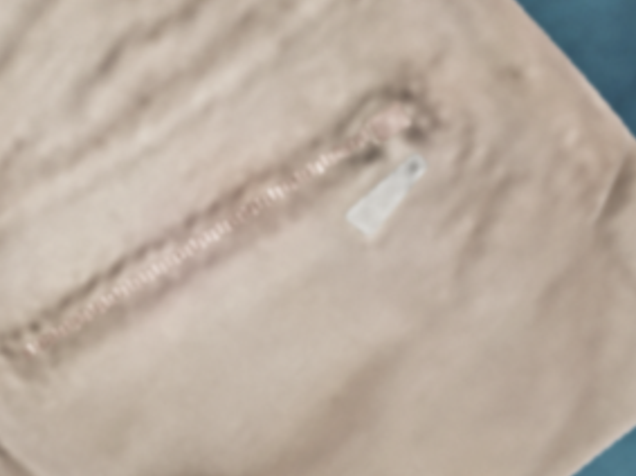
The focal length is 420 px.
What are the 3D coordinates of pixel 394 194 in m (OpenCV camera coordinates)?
(0.013, -0.010, 0.110)

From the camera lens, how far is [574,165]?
128 mm

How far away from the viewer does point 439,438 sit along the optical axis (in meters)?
0.131

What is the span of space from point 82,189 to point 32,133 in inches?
0.69

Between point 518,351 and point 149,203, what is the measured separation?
101mm

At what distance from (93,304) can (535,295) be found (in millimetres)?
110

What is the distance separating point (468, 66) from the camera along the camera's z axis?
0.383 ft

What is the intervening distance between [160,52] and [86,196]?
0.037 meters

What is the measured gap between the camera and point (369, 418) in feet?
0.394

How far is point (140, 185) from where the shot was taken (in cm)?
9.1

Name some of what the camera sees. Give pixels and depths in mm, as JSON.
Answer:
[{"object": "folded brown trousers", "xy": [239, 144], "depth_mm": 99}]

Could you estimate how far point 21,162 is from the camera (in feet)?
0.264

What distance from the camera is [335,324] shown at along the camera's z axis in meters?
0.110

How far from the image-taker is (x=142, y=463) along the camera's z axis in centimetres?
9.7

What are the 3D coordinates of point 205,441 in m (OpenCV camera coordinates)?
(-0.029, 0.050, 0.101)
